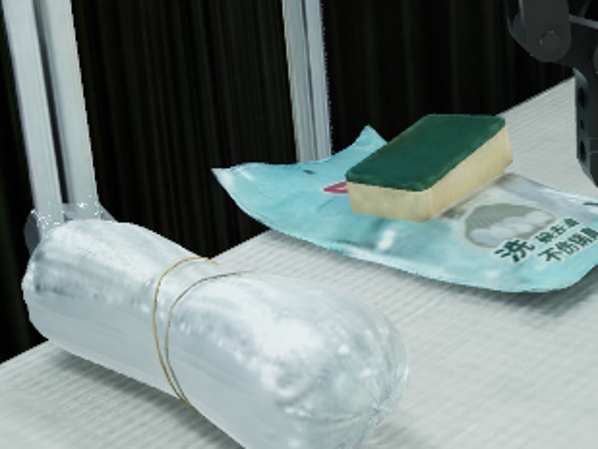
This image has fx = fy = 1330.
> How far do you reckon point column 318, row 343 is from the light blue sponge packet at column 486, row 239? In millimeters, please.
252 millimeters
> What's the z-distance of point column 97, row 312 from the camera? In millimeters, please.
662 millimeters
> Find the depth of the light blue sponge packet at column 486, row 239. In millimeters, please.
784 millimeters
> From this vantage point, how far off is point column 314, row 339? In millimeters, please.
559 millimeters
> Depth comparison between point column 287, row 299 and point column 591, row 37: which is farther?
point column 287, row 299
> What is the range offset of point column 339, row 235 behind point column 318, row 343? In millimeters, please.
279 millimeters
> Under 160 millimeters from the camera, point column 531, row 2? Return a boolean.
false
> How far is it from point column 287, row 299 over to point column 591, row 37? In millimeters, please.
251 millimeters
